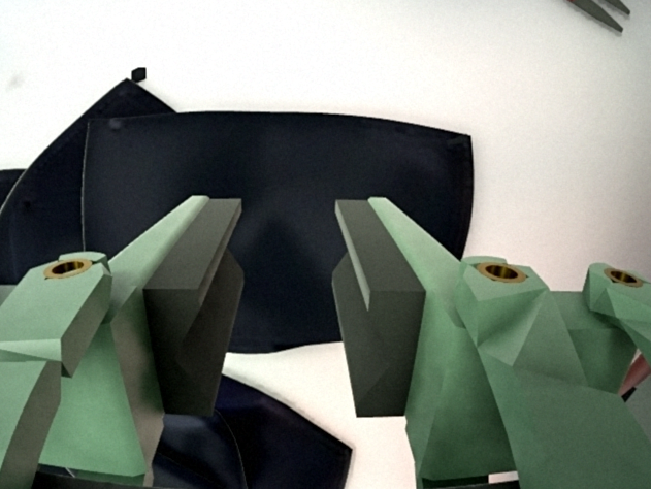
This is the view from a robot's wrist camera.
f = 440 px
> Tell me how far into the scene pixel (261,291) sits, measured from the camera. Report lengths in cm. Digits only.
25.5
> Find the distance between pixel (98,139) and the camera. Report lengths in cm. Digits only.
23.5
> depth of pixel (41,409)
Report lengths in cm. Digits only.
2.5
